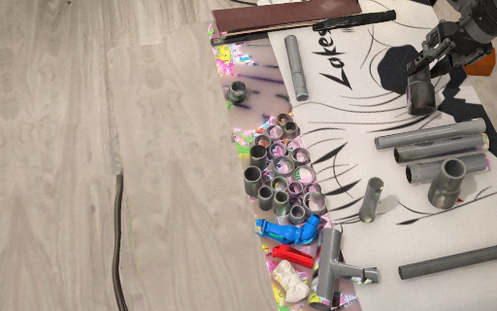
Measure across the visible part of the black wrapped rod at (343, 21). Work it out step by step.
Real size ~ 15.0 cm
Opposite edges: (311, 26), (396, 14)
Size in the image = sqrt((396 - 311)**2 + (26 - 14)**2) = 86 px
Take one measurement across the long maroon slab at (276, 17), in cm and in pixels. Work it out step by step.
Real size ~ 25.9 cm
Opposite edges: (215, 24), (361, 9)
Size in the image = sqrt((361 - 215)**2 + (24 - 9)**2) = 147 px
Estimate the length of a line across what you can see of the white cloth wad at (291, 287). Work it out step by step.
Real size ~ 5.6 cm
Opposite edges: (276, 267), (301, 299)
Size in the image = sqrt((301 - 276)**2 + (299 - 267)**2) = 41 px
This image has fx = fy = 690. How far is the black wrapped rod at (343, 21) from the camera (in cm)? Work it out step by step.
Distance from the camera = focal length * real size / size in the image = 690 * 15.0 / 86 = 120.3 cm
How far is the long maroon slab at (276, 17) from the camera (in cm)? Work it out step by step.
Distance from the camera = focal length * real size / size in the image = 690 * 25.9 / 147 = 121.6 cm
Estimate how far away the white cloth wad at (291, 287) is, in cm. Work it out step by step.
Distance from the camera = focal length * real size / size in the image = 690 * 5.6 / 41 = 94.2 cm
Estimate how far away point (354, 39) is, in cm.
119.1
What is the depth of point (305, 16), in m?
1.21
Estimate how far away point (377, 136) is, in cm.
108.5
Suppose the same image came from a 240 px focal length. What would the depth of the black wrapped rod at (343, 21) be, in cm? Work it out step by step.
Distance from the camera = focal length * real size / size in the image = 240 * 15.0 / 86 = 41.9 cm
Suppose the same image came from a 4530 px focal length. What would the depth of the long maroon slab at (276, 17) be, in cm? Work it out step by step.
Distance from the camera = focal length * real size / size in the image = 4530 * 25.9 / 147 = 798.1 cm
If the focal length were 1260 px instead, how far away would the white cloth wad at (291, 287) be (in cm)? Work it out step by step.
Distance from the camera = focal length * real size / size in the image = 1260 * 5.6 / 41 = 172.1 cm
